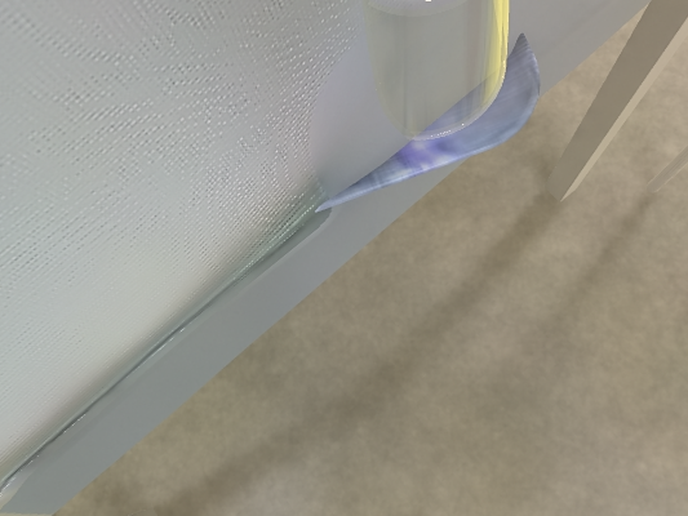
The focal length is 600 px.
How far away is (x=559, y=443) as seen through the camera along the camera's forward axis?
93.5 cm

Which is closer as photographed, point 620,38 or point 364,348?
point 364,348

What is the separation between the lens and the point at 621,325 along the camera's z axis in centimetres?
96.9

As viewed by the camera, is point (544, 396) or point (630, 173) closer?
point (544, 396)

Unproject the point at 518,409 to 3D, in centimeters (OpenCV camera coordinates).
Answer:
(27.8, 24.2, 95.4)

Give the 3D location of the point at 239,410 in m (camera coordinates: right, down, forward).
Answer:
(-0.175, 0.256, 1.004)

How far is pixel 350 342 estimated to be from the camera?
1011 mm

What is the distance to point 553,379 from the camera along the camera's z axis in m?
0.960

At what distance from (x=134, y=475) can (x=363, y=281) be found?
50.0 centimetres

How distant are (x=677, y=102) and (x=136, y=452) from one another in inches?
43.82

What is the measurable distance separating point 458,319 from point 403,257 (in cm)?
14.2

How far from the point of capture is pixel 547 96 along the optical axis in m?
1.083

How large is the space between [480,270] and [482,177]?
16.9 cm

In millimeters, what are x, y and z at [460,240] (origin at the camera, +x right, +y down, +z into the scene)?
(201, -30, 1034)

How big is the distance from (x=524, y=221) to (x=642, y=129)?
26.7 cm

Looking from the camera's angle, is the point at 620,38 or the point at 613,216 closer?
the point at 613,216

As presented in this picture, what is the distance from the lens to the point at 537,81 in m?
0.281

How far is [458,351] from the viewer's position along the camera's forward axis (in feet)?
3.240

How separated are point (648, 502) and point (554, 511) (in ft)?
0.459

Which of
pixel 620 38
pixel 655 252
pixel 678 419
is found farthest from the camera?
pixel 620 38

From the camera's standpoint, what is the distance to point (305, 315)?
103.2 cm

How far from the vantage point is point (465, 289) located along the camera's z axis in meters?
1.012

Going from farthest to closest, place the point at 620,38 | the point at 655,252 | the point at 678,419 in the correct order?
the point at 620,38 > the point at 655,252 > the point at 678,419
